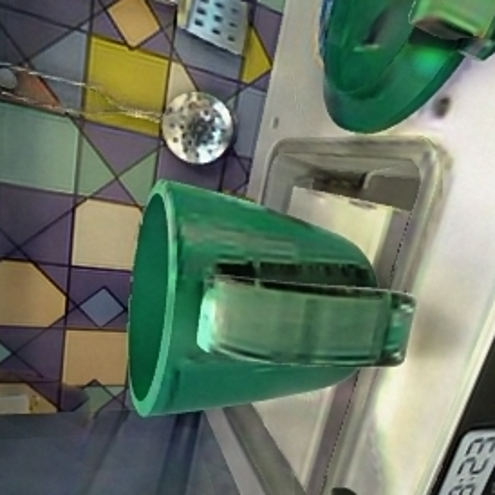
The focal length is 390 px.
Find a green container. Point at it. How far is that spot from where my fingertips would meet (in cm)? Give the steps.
Where the fingertips would meet: at (270, 493), depth ≈ 10.2 cm
Green container: at (215, 335), depth ≈ 11.8 cm
Ahead = object depth - fingertip depth = 11.8 - 10.2 = 1.6 cm
Right of the fingertips ≈ -1.5 cm
Down from the fingertips ≈ -4.0 cm
Total distance = √(ahead² + right² + down²) = √(1.6² + (-1.5)² + (-4.0)²) = 4.6 cm
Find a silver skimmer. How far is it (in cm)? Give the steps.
Location: (208, 121)
Opposite edges: (171, 102), (221, 152)
Span in the image = √((221 - 171)² + (152 - 102)²) = 71 px
True span ≈ 4.7 cm
Distance from the camera = focal length × true span / span in the image = 390 × 4.7 / 71 = 25.8 cm
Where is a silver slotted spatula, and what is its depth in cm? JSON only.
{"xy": [217, 28], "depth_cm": 25.9}
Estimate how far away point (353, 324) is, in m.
0.116
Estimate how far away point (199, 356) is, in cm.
13.3
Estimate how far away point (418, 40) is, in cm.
14.2
